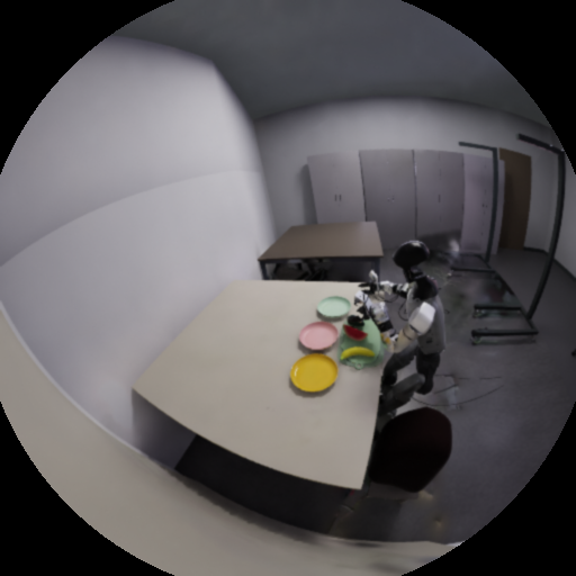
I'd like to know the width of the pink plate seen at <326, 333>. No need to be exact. Maybe 20 centimetres.
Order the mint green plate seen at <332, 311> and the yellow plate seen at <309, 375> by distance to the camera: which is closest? That would be the yellow plate.
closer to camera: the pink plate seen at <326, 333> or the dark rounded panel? Pretty sure it's the dark rounded panel.
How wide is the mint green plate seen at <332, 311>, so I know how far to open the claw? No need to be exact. That'd be about 19 centimetres.
